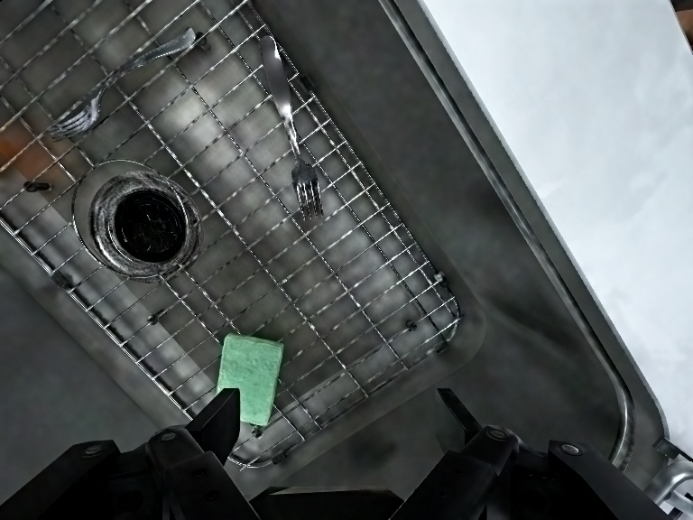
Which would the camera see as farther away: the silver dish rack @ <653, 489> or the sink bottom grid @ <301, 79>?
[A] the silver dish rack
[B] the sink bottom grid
B
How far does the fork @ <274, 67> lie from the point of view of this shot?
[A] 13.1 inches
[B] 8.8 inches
A
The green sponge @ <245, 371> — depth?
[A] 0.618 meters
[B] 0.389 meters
B
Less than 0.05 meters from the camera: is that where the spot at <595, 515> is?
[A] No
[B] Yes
A
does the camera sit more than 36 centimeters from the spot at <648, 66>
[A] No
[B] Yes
A
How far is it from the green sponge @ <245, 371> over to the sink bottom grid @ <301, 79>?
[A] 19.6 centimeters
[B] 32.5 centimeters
B
